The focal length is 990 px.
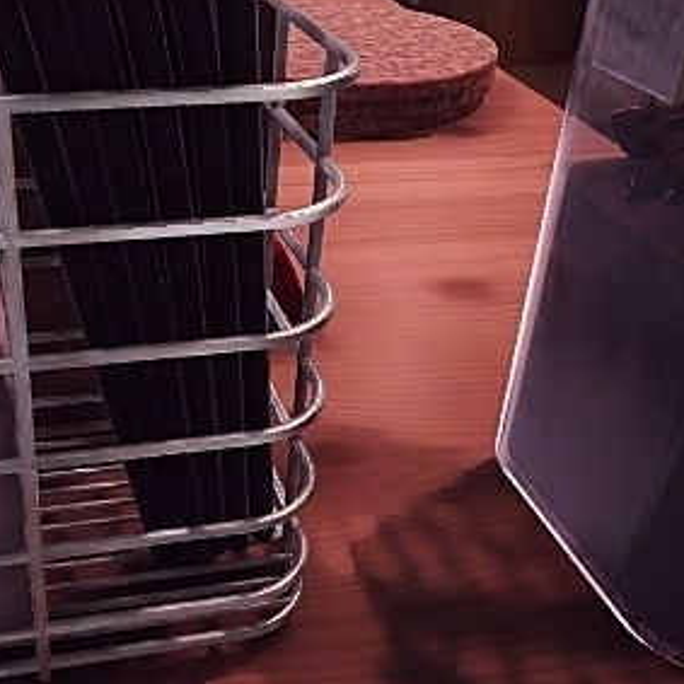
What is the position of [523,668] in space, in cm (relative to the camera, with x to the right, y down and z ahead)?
(3.8, 7.1, 22.5)

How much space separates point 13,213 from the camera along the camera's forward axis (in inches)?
5.83

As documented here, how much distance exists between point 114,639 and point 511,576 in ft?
0.32

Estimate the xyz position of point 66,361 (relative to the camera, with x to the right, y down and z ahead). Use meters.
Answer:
(-0.047, 0.003, 0.165)

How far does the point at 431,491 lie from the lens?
0.27 metres

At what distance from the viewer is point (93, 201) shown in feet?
0.52

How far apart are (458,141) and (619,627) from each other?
330 millimetres

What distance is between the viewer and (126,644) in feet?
0.68

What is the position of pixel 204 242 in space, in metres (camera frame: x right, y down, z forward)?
(-0.025, -0.018, 0.174)

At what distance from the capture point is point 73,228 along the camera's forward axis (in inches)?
6.06

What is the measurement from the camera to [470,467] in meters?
0.28

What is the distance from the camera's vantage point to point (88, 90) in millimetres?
151

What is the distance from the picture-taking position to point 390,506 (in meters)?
0.27

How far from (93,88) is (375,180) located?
1.076 feet

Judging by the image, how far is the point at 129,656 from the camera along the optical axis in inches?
8.11

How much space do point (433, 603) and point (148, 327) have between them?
103mm
